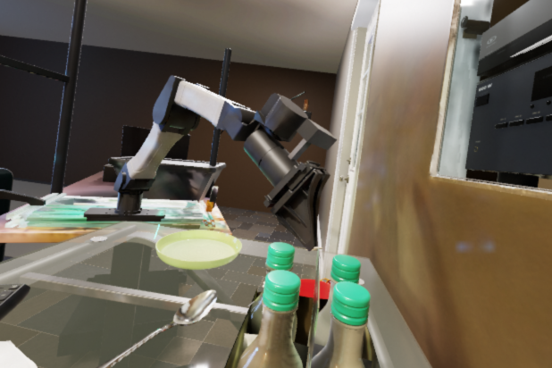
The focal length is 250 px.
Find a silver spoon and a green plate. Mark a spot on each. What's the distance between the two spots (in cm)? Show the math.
Silver spoon: at (199, 311), depth ≈ 37.3 cm
Green plate: at (180, 247), depth ≈ 58.6 cm
Offset across the image ≈ 12.8 cm
Depth offset = 58.6 - 37.3 = 21.3 cm
Straight-line distance = √(offset across the image² + depth offset²) = √(12.8² + 21.3²) = 24.9 cm
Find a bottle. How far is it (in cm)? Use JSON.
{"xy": [351, 306], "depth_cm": 16.4}
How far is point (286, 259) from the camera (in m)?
0.228
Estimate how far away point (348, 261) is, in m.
0.226
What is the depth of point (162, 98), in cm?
59.0
